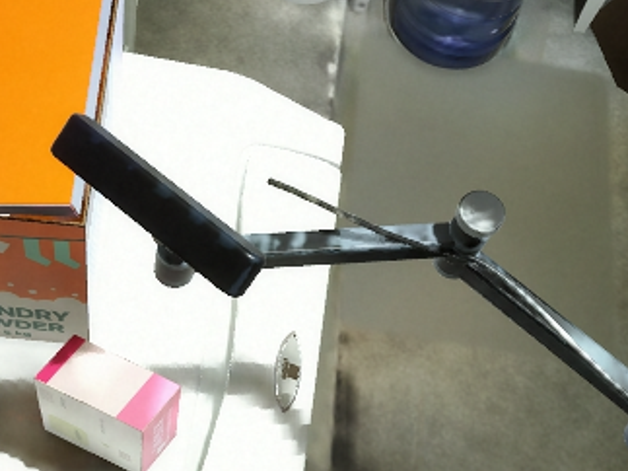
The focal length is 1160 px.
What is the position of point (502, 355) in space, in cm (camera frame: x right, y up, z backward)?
(36.4, -23.2, -227.2)

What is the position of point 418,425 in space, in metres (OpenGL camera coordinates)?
(0.195, -0.354, -2.179)

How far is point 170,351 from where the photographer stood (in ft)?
3.90

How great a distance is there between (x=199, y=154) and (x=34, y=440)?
37.3 cm

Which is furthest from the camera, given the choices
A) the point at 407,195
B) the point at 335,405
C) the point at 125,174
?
the point at 407,195

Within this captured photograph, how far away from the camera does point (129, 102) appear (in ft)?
4.31

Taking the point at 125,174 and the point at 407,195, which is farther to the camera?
the point at 407,195

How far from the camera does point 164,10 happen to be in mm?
2509

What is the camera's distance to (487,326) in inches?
90.35

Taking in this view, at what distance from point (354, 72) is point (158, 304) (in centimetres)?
139.5

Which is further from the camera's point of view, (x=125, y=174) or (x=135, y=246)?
(x=135, y=246)

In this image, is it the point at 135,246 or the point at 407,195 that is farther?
the point at 407,195

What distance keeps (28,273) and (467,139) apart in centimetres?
159.0

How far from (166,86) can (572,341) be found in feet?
2.02

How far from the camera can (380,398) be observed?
86.22 inches

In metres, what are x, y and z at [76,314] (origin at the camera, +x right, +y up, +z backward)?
(-0.229, -0.076, -1.103)

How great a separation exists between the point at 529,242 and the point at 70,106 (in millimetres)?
1585

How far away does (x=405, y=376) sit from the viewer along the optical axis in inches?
87.33

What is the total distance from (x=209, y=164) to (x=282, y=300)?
174mm

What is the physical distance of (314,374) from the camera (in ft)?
4.25

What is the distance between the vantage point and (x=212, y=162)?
1.30 meters

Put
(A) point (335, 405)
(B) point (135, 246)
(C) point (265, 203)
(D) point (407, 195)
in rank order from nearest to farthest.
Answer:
1. (B) point (135, 246)
2. (C) point (265, 203)
3. (A) point (335, 405)
4. (D) point (407, 195)

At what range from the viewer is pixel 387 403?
2187mm
